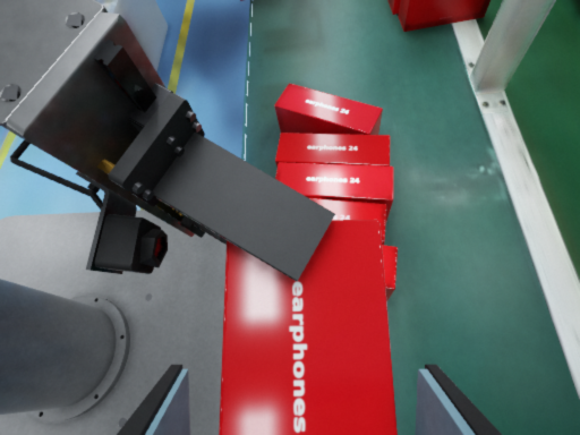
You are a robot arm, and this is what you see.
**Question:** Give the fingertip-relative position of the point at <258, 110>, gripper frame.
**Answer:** About 0.051m left, 0.185m up and 0.389m forward.

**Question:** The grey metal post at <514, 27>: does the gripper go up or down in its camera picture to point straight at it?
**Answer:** It's up.

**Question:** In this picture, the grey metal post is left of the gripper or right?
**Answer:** Right, judging by the image.

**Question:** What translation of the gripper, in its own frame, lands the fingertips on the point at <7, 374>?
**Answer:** It's 0.317m left, 0.131m down and 0.231m forward.

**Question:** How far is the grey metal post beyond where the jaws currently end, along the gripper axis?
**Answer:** Around 0.267m forward.

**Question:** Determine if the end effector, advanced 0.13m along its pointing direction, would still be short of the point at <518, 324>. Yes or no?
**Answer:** Yes

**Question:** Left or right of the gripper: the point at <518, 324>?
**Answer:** My answer: right.

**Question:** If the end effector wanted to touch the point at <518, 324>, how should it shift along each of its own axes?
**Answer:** You'd move 0.215m right, 0.057m down and 0.193m forward.

